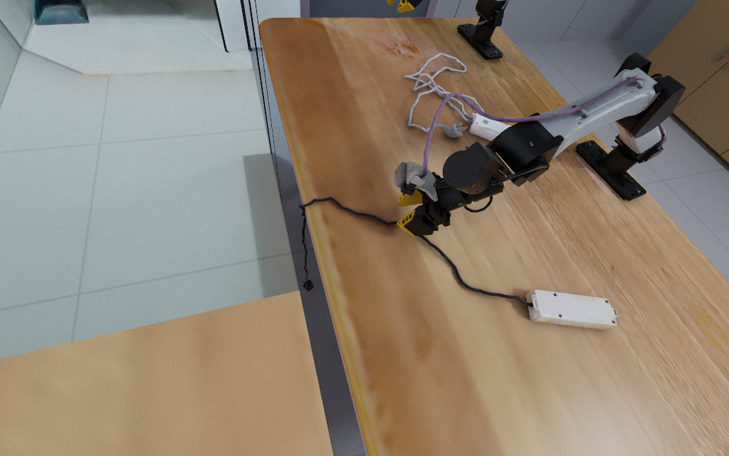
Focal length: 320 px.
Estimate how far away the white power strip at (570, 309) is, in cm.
60.9
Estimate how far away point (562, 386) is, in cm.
55.0
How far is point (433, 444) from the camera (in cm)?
47.8
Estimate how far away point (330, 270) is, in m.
0.60
